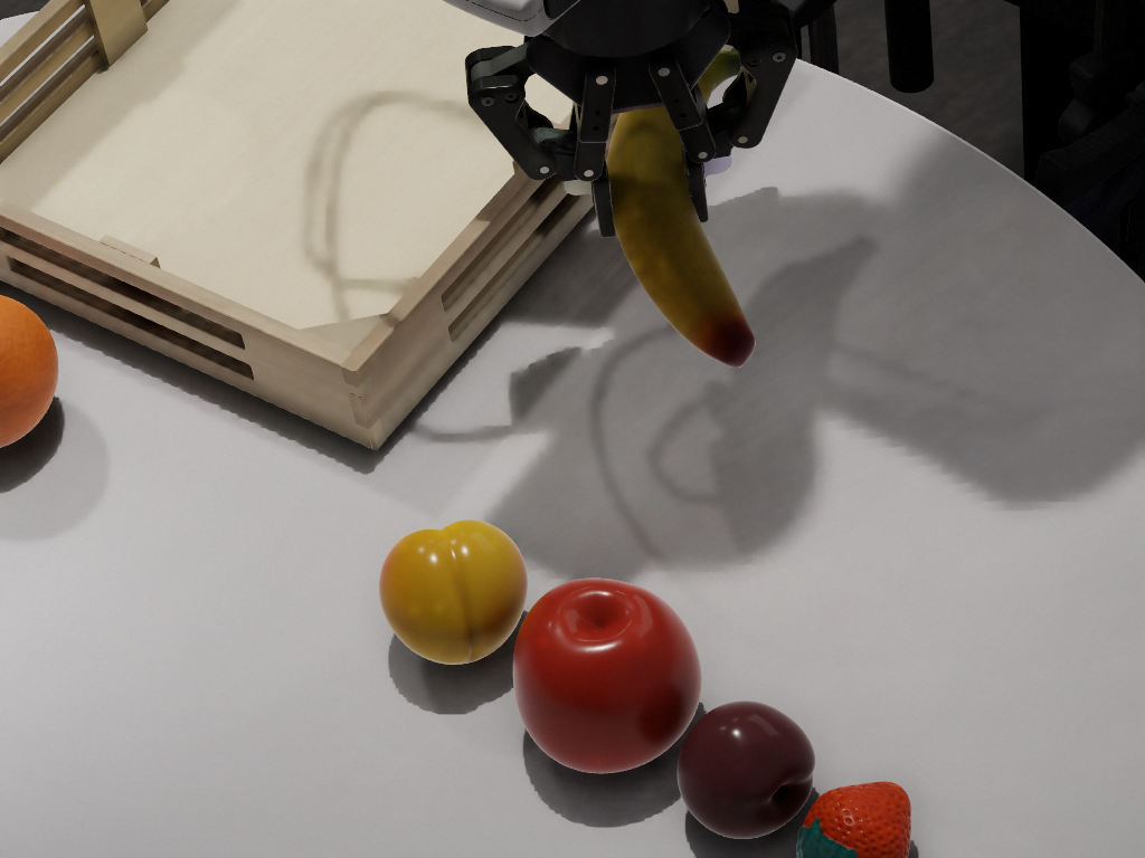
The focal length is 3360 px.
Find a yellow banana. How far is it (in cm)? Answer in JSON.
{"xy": [679, 256], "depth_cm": 140.3}
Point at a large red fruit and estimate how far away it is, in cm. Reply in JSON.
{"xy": [621, 682], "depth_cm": 130.0}
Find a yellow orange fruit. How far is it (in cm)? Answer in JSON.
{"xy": [460, 600], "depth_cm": 135.4}
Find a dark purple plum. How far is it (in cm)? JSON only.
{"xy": [745, 787], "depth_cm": 128.5}
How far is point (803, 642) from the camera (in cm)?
137.8
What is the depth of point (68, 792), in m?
1.375
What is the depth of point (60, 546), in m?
1.463
